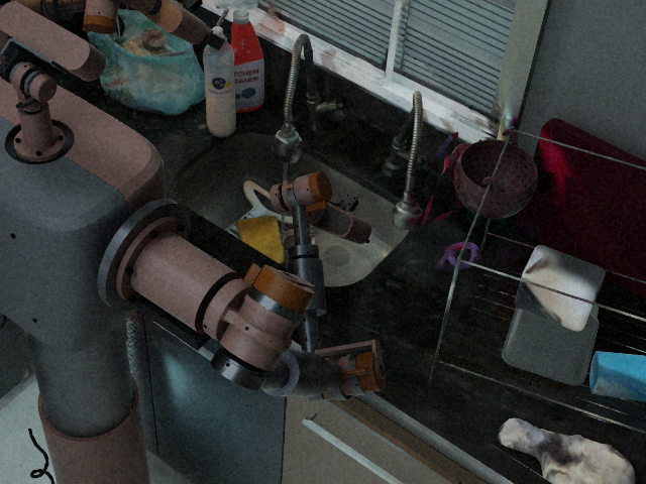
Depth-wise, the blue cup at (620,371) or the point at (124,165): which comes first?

the point at (124,165)

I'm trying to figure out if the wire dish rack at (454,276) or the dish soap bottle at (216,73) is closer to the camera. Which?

the wire dish rack

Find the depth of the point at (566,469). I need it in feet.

5.7 ft

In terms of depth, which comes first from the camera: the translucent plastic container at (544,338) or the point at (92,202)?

the point at (92,202)

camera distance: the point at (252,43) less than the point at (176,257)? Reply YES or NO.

NO

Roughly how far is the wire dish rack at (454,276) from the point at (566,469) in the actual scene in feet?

1.3 ft

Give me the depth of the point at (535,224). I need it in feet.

6.8 ft

